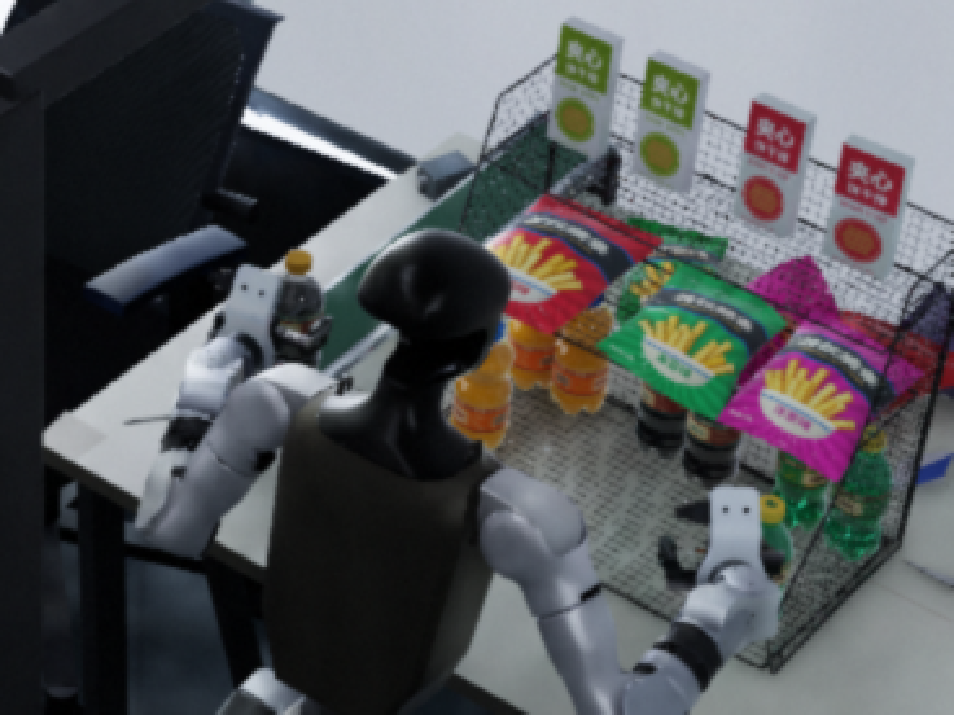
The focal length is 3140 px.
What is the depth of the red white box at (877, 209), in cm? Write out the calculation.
Actual size ≈ 7.4 cm
Endpoints: (832, 201), (904, 215)
Size in the image = √((904 - 832)² + (215 - 201)²) = 73 px
Distance = focal length × actual size / size in the image = 3140 × 7.4 / 73 = 318.3 cm
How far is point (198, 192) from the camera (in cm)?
407.4
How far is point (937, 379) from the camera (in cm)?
321.0
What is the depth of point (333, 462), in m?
2.86
